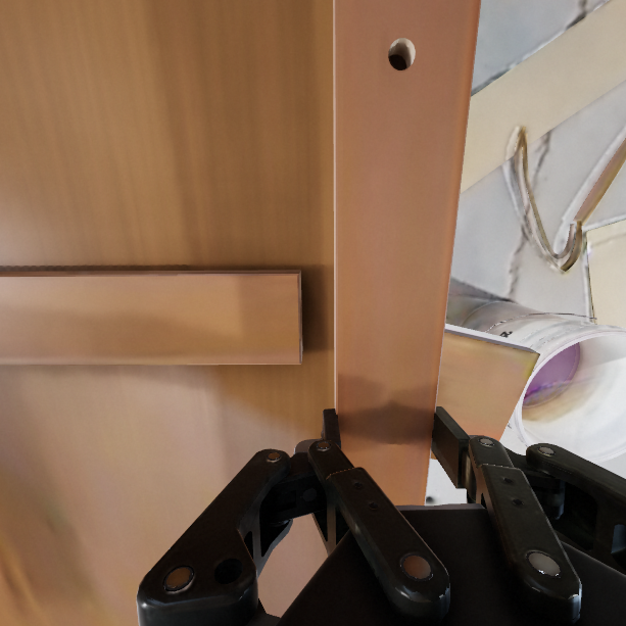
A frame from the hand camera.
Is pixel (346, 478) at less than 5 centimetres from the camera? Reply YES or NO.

NO

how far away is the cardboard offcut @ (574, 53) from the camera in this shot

approximately 76.9 centimetres

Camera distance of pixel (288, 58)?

approximately 15.3 centimetres

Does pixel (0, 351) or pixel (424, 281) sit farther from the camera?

pixel (0, 351)

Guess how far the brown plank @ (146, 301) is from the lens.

approximately 16.6 centimetres

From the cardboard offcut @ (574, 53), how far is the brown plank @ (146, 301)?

approximately 115.2 centimetres

